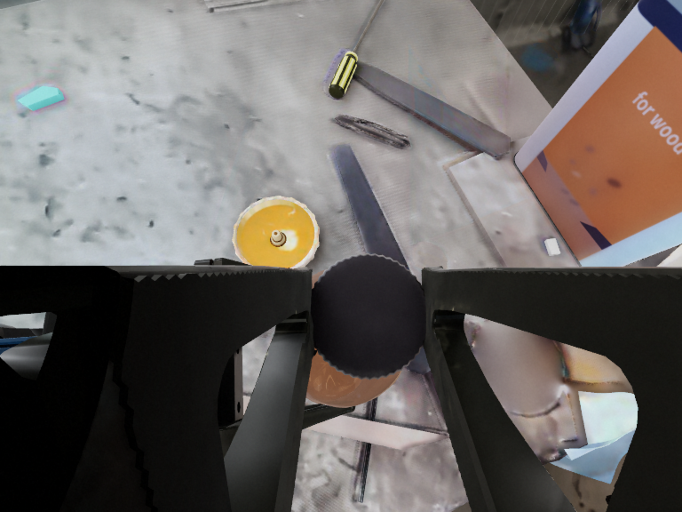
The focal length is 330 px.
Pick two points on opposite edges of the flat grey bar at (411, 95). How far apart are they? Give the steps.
Physical size ≈ 26.0 cm
Endpoints: (357, 64), (509, 151)
Size in pixels = sqrt((509 - 357)^2 + (151 - 64)^2) = 175 px
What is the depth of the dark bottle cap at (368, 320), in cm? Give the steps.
Physical size ≈ 2.9 cm
Endpoints: (368, 253), (368, 379)
Size in pixels = 379 - 253 = 126 px
Distance from the camera = focal length * physical size / size in pixels = 330 * 2.9 / 126 = 7.6 cm
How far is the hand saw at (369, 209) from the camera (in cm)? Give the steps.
Physical size ≈ 3.6 cm
Endpoints: (354, 216), (379, 205)
Size in pixels = sqrt((379 - 354)^2 + (216 - 205)^2) = 27 px
Distance from the camera = focal length * physical size / size in pixels = 330 * 3.6 / 27 = 44.0 cm
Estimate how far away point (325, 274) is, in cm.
8.0
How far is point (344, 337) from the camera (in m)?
0.076
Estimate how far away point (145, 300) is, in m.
0.016
